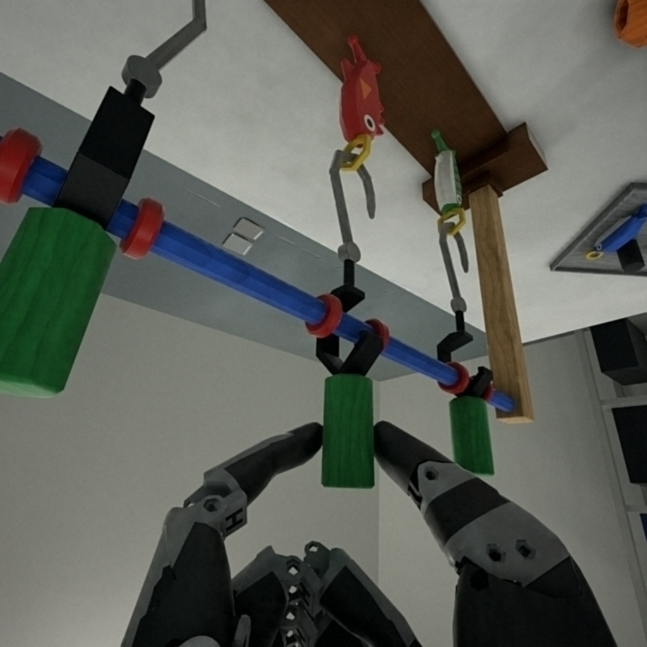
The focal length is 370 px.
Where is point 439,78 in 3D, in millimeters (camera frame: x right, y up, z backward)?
(73, 155, -233)

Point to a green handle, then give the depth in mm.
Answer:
(354,406), 116 mm

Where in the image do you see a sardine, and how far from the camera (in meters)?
[610,235], 0.342 meters

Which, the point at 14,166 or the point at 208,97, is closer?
the point at 14,166

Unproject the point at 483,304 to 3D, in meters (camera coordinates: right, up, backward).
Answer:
(0.106, 0.012, -0.246)

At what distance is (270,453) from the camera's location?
0.357ft

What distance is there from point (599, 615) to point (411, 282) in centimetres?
40.5

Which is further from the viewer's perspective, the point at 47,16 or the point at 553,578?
the point at 47,16

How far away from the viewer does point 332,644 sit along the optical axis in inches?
4.16

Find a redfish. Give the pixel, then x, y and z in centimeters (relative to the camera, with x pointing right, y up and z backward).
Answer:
(365, 107), at (2.0, 10.4, -17.7)

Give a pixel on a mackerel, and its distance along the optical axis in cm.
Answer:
(447, 182), 22.9 cm

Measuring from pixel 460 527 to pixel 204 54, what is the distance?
28.5 cm

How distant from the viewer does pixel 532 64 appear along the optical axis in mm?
227

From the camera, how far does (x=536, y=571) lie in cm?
8.2

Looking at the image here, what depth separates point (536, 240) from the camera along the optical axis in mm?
373

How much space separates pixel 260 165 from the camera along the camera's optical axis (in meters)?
0.313

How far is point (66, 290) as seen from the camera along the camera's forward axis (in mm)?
68

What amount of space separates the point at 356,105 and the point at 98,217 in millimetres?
138

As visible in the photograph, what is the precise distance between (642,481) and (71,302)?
206.3 cm

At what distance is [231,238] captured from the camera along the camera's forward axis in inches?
62.39

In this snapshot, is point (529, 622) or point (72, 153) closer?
point (529, 622)
